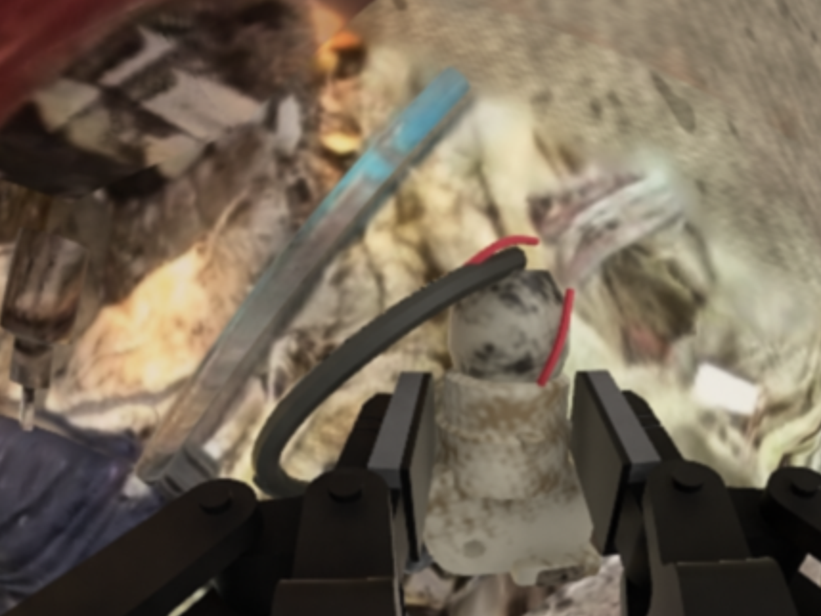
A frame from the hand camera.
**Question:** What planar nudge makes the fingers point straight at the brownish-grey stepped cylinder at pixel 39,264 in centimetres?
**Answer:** 20.9 centimetres to the left; 2.2 centimetres up

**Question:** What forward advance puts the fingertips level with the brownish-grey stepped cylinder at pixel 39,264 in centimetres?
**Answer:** about 5.9 centimetres

